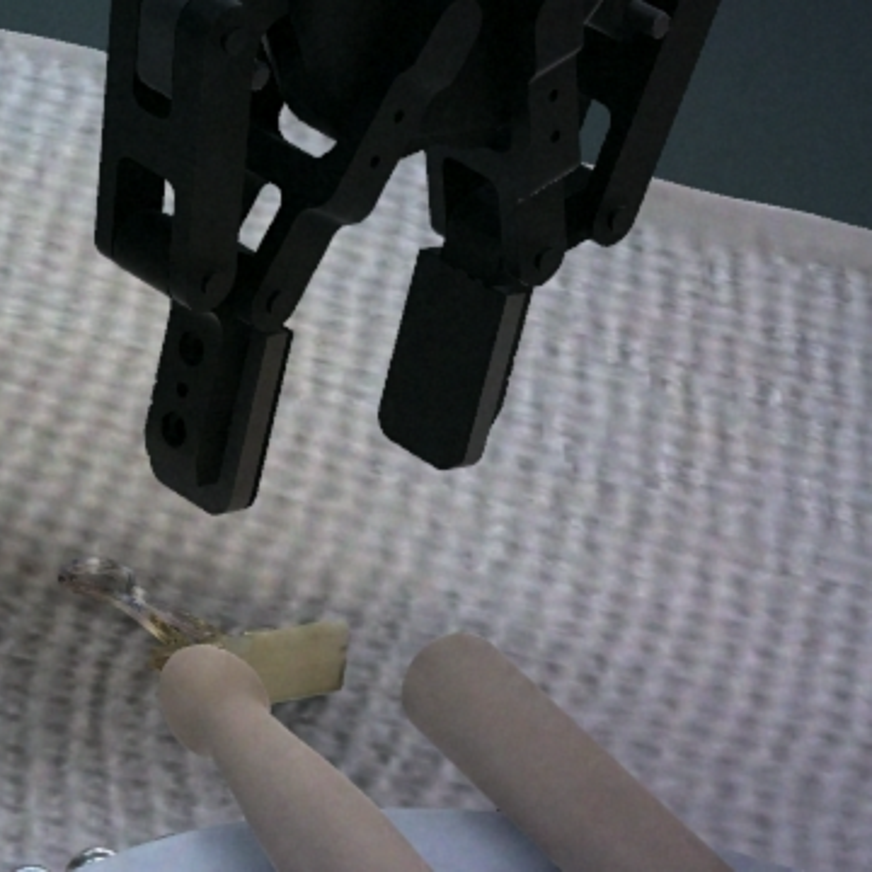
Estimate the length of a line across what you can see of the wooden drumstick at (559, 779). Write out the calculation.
True size ≈ 1.5 cm
Edge pixels: (517, 825), (596, 741)
Size in the image = √((596 − 517)² + (825 − 741)²) = 115 px
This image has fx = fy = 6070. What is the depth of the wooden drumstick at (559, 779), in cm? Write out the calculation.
Distance from the camera = focal length × true size ÷ size in the image = 6070 × 1.5 ÷ 115 = 79.2 cm
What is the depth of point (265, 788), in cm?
77.5
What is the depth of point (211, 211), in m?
1.050
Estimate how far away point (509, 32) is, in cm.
108.3
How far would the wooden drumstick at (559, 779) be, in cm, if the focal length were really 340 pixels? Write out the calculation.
Distance from the camera = focal length × true size ÷ size in the image = 340 × 1.5 ÷ 115 = 4.4 cm
